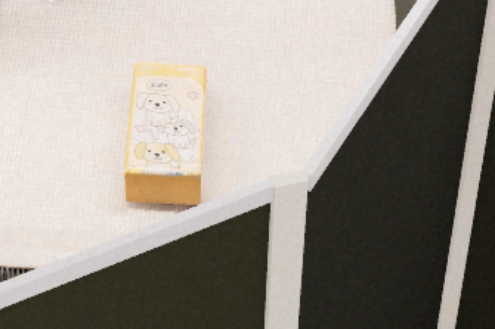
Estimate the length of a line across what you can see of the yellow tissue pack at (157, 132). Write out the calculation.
Physical span ~ 13.0 cm
Endpoints: (127, 131), (203, 135)
Apparent span = sqrt((203 - 127)**2 + (135 - 131)**2) = 76 px
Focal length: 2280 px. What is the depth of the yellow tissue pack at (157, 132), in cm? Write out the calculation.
Distance = focal length * physical span / apparent span = 2280 * 13.0 / 76 = 390.0 cm
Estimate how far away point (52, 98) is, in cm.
403.1
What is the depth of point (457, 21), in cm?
301.3
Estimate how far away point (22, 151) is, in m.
3.95
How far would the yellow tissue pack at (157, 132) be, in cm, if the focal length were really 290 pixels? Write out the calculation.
Distance = focal length * physical span / apparent span = 290 * 13.0 / 76 = 49.6 cm
